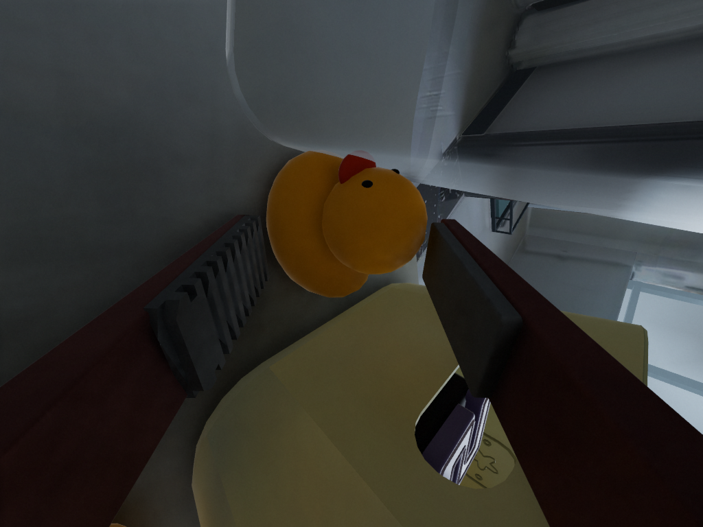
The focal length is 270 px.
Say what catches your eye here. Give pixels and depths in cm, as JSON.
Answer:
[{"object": "black rack", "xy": [493, 201], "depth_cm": 151.5}]

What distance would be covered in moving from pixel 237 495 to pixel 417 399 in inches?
2.05

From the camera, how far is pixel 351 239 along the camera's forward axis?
0.066 metres

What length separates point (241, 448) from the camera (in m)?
0.075

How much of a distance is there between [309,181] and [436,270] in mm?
43

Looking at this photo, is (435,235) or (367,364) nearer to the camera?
(435,235)

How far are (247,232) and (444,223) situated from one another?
51 mm

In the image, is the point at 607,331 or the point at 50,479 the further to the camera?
the point at 607,331

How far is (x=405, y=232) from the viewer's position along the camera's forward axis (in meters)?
0.065

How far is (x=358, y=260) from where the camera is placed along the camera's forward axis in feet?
0.229

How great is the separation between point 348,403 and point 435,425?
4.0 cm

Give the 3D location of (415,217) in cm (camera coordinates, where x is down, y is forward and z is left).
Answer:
(-1.2, 6.6, -1.6)

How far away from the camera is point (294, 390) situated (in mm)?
86

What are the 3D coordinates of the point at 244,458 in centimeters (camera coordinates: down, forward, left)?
(5.3, 7.2, 2.9)

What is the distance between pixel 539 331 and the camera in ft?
0.116

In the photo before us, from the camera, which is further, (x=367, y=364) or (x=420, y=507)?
(x=367, y=364)

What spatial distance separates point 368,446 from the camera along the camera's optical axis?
65 millimetres

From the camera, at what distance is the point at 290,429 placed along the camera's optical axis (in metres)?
0.074
